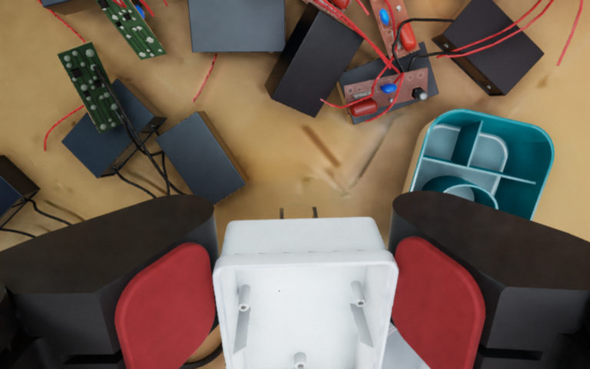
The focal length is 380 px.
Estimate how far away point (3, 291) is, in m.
0.078
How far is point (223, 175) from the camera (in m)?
0.212
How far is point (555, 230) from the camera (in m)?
0.101
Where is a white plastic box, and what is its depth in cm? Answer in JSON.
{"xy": [323, 269], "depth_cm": 13.9}
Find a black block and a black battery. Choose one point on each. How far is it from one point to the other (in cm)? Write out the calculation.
Black block: at (191, 136), depth ≈ 20.8 cm
Black battery: at (311, 69), depth ≈ 19.0 cm
Gap across the image ≈ 7.1 cm
Depth gap = 20.8 - 19.0 = 1.8 cm
Straight-line distance = √(gap across the image² + depth gap²) = √(7.1² + 1.8²) = 7.3 cm
